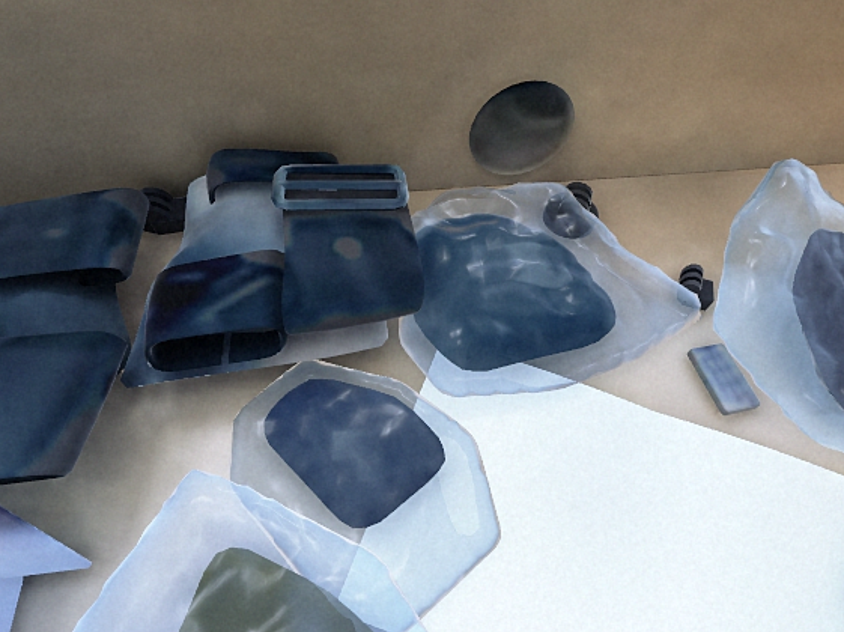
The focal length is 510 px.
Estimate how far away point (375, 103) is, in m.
0.222
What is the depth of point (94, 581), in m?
0.163
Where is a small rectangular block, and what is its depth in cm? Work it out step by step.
Position in the image: (716, 379)
Opposite edges: (704, 346), (742, 412)
Apparent size = √((742 − 704)² + (412 − 346)²) = 76 px
Physical size ≈ 3.4 cm
Depth = focal length × physical size / apparent size = 510 × 3.4 / 76 = 22.8 cm
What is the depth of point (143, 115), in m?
0.203
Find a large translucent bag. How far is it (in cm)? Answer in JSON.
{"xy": [834, 370], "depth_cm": 21.2}
